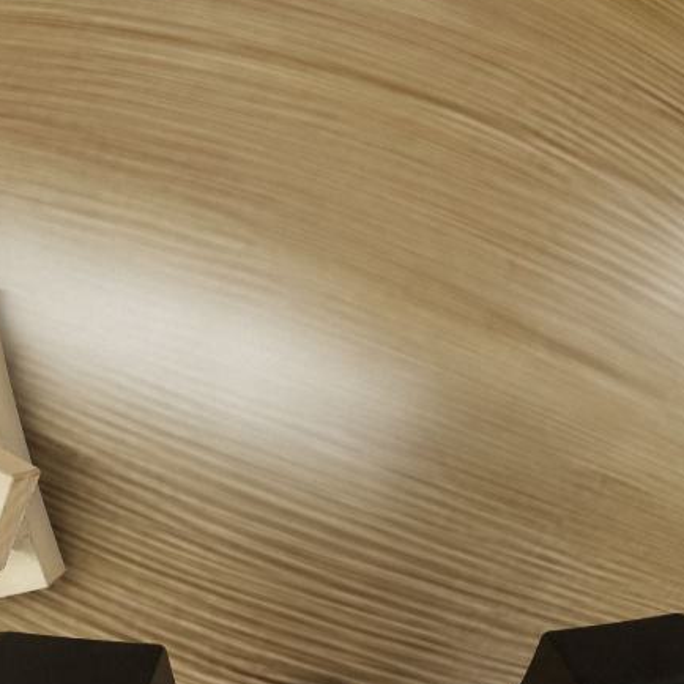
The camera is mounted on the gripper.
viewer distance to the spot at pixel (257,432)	15.6cm
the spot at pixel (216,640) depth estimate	14.9cm
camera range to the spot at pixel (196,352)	15.7cm
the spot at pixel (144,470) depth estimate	15.2cm
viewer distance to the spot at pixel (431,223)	16.5cm
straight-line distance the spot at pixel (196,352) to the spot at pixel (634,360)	13.2cm
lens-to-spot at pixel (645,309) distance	16.8cm
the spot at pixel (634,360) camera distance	16.6cm
